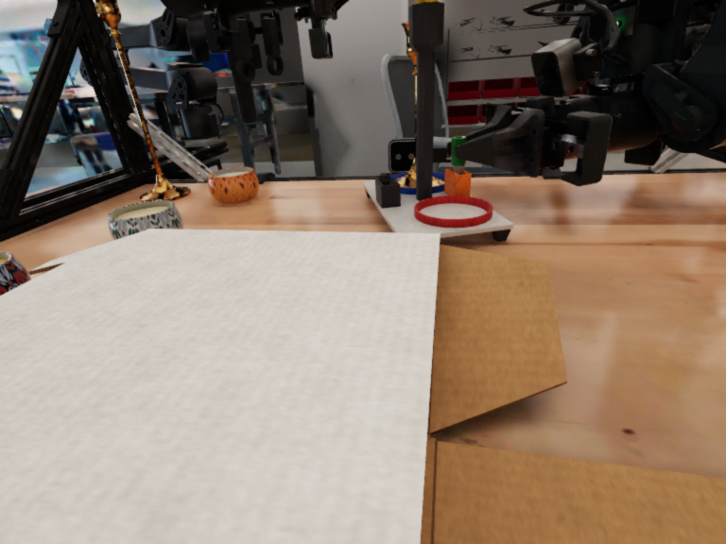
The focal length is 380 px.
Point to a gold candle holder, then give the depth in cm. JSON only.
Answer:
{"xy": [161, 189], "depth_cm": 51.8}

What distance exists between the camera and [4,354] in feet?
0.456

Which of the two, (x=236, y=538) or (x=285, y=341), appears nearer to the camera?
(x=236, y=538)

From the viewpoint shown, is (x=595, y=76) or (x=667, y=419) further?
(x=595, y=76)

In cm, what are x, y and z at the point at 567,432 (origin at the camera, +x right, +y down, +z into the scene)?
(8.5, 6.6, 15.6)

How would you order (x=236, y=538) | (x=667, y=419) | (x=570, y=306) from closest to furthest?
(x=236, y=538)
(x=667, y=419)
(x=570, y=306)

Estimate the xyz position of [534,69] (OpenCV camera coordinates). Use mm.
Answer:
(166, -196, 363)

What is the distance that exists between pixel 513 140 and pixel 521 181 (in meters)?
0.149

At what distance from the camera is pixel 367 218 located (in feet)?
1.314

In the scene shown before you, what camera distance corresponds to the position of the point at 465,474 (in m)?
0.139

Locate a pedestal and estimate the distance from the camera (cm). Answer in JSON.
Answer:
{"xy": [451, 213], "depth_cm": 34.3}

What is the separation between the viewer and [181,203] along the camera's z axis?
0.498 meters

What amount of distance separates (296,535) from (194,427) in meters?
0.043

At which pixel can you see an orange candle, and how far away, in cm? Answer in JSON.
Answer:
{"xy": [223, 191], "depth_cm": 46.0}

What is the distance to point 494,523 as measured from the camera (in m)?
0.123

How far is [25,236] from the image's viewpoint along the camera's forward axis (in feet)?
1.377

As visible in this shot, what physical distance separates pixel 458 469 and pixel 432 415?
0.90 inches

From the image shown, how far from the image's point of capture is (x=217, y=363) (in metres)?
0.127

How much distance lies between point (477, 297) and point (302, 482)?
0.126 meters

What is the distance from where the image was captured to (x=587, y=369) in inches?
7.32
